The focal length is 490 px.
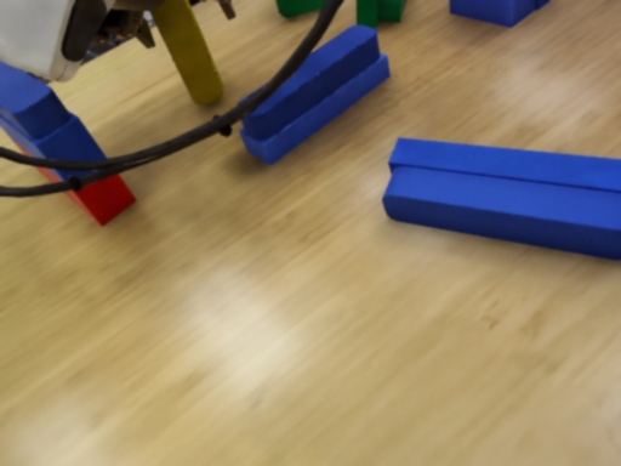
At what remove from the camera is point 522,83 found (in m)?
0.35

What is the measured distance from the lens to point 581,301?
23.1 cm

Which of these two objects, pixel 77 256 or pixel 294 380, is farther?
pixel 77 256

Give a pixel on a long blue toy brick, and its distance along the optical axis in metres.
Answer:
(484, 178), 0.256 metres

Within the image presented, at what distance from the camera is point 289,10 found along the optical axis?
499 mm

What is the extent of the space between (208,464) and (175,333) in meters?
0.08

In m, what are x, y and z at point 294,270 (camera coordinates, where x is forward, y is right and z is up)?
(0.286, -0.009, -0.021)

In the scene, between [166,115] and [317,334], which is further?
[166,115]

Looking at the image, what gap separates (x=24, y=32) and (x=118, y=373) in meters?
0.17

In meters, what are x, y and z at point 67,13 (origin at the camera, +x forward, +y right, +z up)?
(0.203, -0.100, 0.090)

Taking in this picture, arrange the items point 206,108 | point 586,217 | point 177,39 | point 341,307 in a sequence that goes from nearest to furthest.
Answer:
point 586,217, point 341,307, point 177,39, point 206,108

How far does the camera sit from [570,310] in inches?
9.03

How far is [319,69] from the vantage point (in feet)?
1.14

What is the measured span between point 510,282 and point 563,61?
0.654 feet

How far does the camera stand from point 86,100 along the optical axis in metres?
0.50

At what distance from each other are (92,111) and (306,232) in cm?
29.8

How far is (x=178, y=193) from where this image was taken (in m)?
0.36

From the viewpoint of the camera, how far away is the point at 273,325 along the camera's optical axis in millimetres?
264
